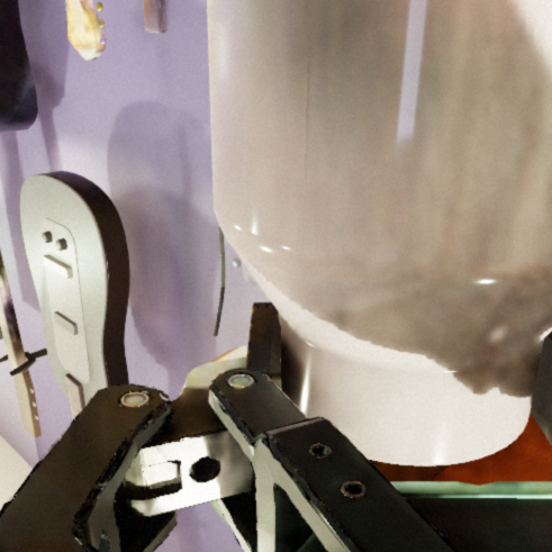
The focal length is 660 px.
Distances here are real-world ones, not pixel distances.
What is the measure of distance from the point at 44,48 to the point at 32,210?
1.166 ft

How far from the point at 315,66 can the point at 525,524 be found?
0.233ft

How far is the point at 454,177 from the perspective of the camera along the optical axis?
0.095 metres

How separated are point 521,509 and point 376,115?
0.060 metres

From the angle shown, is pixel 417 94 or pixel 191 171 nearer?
pixel 417 94

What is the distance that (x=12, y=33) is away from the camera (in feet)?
4.019

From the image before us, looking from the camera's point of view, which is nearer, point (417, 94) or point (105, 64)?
point (417, 94)

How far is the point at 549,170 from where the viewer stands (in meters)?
0.096

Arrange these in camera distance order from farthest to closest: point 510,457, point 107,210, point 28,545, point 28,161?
point 28,161
point 107,210
point 510,457
point 28,545

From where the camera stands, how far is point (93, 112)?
1221 millimetres

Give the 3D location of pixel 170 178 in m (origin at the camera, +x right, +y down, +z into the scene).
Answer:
(-0.174, -0.160, 1.092)

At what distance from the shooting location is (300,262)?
0.110 m

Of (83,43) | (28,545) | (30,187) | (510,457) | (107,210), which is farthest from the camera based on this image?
(30,187)

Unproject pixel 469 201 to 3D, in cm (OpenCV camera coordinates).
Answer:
(2.8, -1.1, 9.6)

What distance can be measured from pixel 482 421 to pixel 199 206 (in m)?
0.947

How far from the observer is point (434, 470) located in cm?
42.0

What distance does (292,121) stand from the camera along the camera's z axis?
10.3 cm

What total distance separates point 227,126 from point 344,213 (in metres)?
0.029

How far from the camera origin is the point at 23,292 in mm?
1737

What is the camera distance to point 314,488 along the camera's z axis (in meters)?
0.084

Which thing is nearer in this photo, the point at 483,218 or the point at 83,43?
the point at 483,218

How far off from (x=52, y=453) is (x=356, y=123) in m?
0.067

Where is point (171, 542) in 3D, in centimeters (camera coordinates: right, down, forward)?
(-23.7, 60.5, 146.5)
